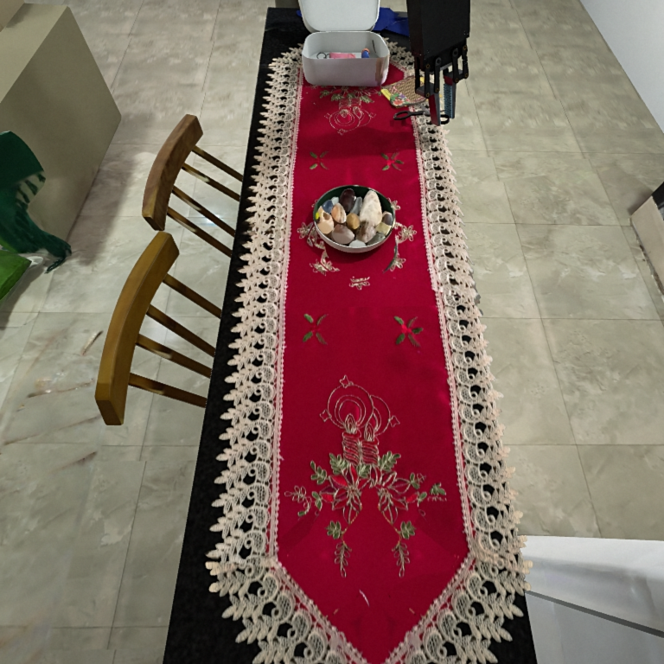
Question: Estimate, in the real 3D scene, the distance from the spot at pixel (510, 532) to the white bowl at pixel (328, 194). Give it in cm. Leave out the unit.
Answer: 58.8

Question: distance from camera to the wooden chair at pixel (136, 290)? Give it in cm. Leave out the unit.
Answer: 79.0

Question: Now determine: the white bowl at pixel (328, 194) or the red lace table runner at pixel (376, 475), which is farther from the camera?
Answer: white bowl

Question: Straight-line distance, the spot at pixel (316, 300) to the red lace table runner at pixel (376, 475)? Give it in cm. Leave out the unit.
Answer: 27.7

Question: Looking at this photo, would you say the spot at pixel (316, 300) is nearer to the camera than the spot at pixel (510, 532)? Reply YES or NO.
Answer: NO.

Question: I need to know which is nearer the camera, the spot at pixel (219, 478) or the spot at pixel (309, 197).
Answer: spot at pixel (219, 478)

